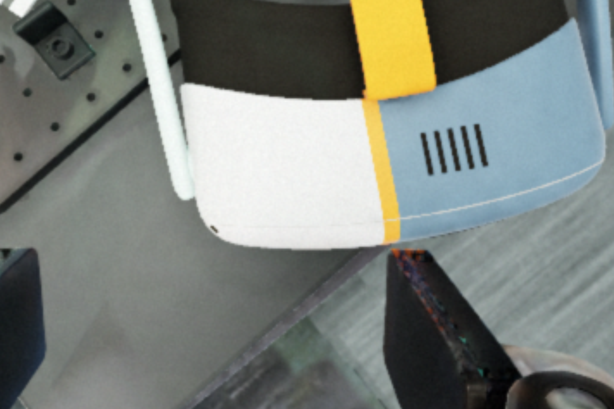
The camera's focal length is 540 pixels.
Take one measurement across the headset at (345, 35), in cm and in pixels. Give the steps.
True size ≈ 19.1 cm
Endpoints: (141, 48), (608, 20)
Apparent size = √((608 - 141)² + (48 - 20)²) = 468 px
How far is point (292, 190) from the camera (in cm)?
20.1
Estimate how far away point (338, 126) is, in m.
0.202
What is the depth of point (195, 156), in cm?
22.3
